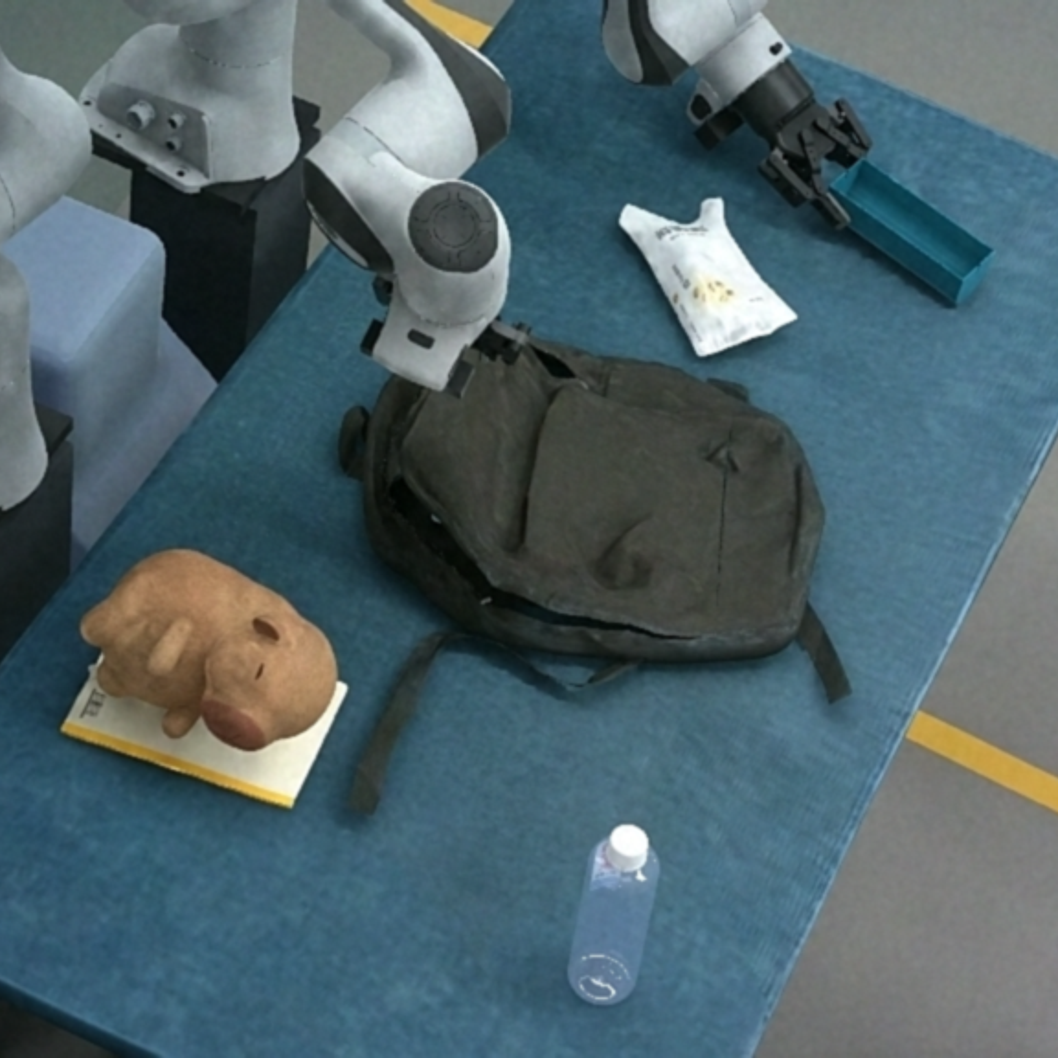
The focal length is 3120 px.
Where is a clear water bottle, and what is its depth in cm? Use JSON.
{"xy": [629, 899], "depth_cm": 244.1}
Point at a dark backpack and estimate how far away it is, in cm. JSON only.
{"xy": [524, 478], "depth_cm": 283.5}
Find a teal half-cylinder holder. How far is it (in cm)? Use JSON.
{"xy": [952, 276], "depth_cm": 310.5}
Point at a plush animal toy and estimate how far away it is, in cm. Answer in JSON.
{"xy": [269, 664], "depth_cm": 253.2}
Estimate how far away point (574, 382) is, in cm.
292.5
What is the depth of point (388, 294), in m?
2.599
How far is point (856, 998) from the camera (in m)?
3.521
